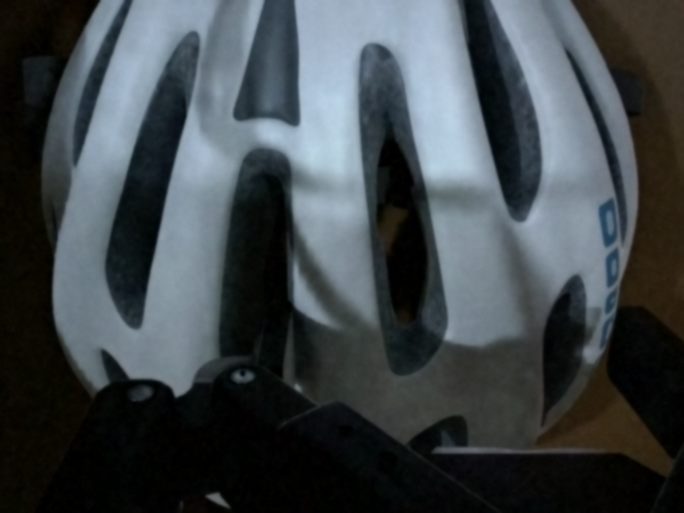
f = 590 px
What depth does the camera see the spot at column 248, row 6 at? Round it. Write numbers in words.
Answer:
fourteen centimetres
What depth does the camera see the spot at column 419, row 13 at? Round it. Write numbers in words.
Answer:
thirteen centimetres
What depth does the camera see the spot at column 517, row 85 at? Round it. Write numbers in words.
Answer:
fifteen centimetres
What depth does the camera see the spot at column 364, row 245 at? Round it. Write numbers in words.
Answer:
fourteen centimetres
